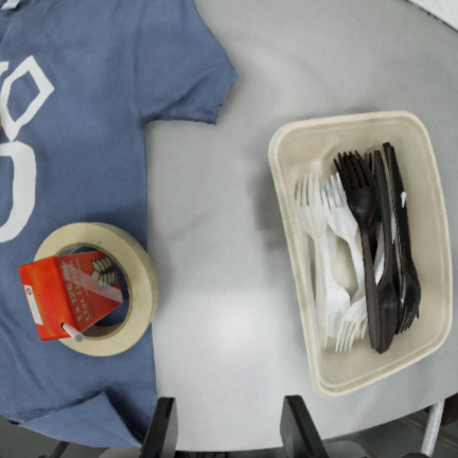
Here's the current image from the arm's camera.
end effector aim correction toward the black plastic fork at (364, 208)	right: 4.5 inches; up: 3.3 inches
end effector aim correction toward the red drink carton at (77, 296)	left: 3.6 inches; up: 1.1 inches
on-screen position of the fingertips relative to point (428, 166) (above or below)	below
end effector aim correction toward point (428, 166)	right: 7.0 inches; up: 4.7 inches
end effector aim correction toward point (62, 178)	left: 5.8 inches; up: 4.4 inches
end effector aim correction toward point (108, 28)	left: 4.7 inches; up: 10.8 inches
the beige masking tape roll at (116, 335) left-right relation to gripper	left
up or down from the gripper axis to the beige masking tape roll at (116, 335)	down
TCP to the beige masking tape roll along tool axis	4.1 inches
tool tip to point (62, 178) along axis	5.3 inches
